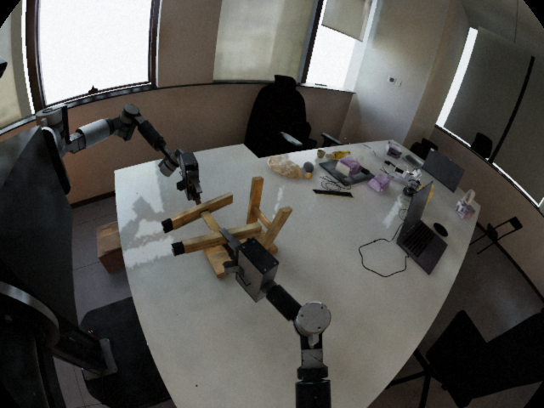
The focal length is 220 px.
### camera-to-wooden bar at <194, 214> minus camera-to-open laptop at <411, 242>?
Roughly -320 millimetres

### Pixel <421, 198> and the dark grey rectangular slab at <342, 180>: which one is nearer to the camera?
Pixel <421, 198>

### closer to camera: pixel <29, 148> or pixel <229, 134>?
Pixel <29, 148>

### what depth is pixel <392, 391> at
Roughly 926 millimetres

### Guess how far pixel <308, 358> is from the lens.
Roughly 325 millimetres

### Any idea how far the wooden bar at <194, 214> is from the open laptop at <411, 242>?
Roughly 951 millimetres

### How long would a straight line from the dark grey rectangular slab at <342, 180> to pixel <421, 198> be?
Roughly 446 millimetres

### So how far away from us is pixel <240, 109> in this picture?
Roughly 2073 millimetres

